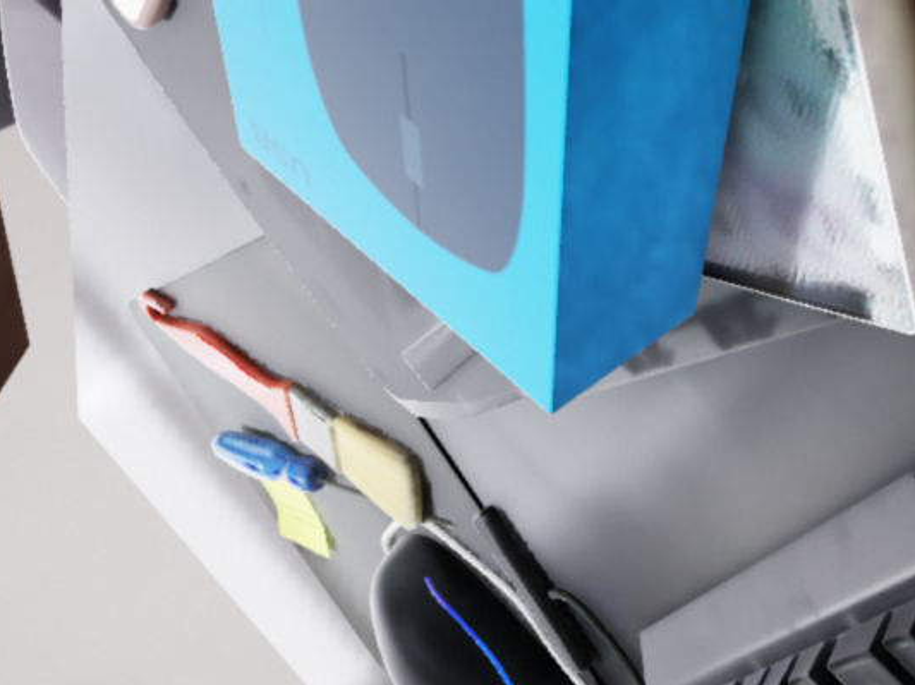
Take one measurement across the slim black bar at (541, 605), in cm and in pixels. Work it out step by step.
Real size ≈ 7.8 cm
Edges: (480, 510), (583, 671)
Size in pixels = √((583 − 480)² + (671 − 510)²) = 191 px
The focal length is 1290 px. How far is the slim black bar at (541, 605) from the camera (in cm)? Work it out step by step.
Distance = focal length × real size ÷ size in pixels = 1290 × 7.8 ÷ 191 = 52.7 cm
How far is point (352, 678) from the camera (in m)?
0.83
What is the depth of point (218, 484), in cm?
78.3
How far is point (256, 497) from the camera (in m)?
0.74
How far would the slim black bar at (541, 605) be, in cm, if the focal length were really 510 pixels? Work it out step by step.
Distance = focal length × real size ÷ size in pixels = 510 × 7.8 ÷ 191 = 20.8 cm
